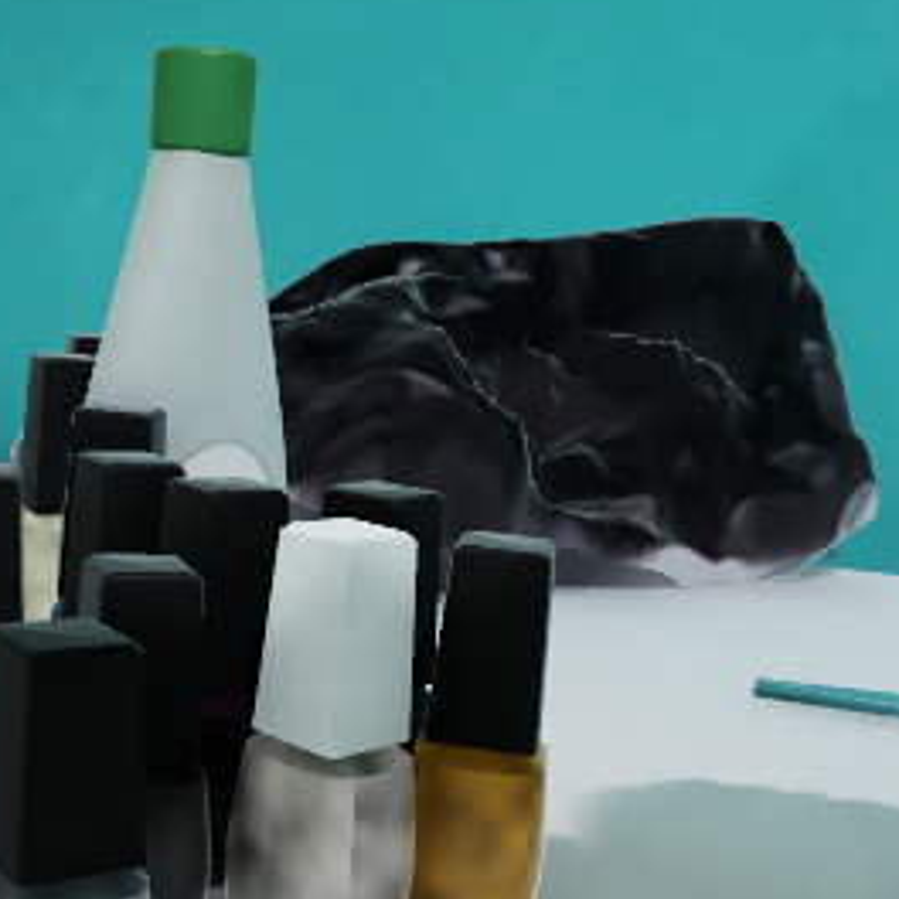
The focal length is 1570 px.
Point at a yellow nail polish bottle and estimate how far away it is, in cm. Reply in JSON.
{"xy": [495, 829], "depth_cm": 26.4}
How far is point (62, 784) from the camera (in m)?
0.204
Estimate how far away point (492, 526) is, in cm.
50.0
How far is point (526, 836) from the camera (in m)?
0.266
